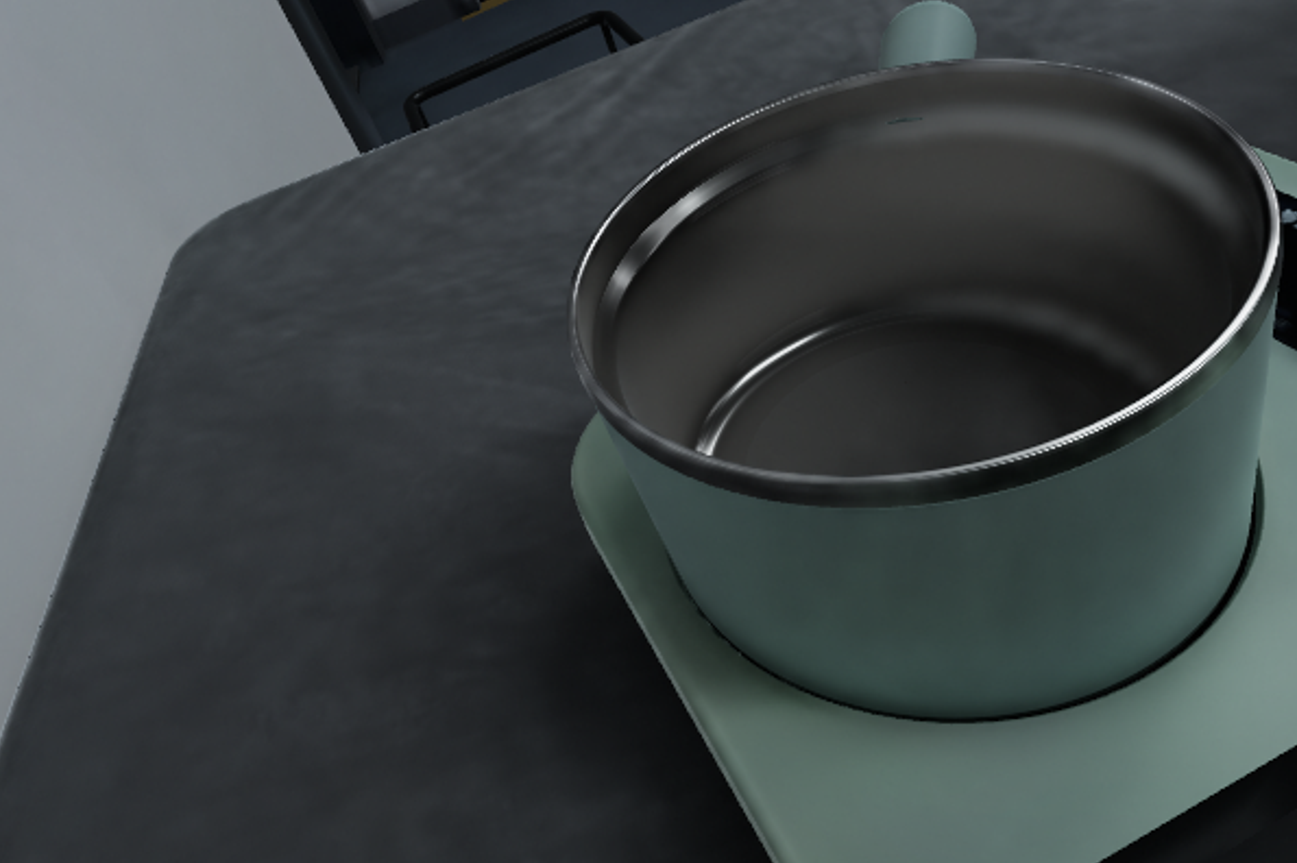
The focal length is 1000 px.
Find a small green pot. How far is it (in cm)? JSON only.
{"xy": [931, 432], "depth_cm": 29.8}
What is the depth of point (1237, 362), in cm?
18.6
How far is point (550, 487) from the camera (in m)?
0.420
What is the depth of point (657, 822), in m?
0.298
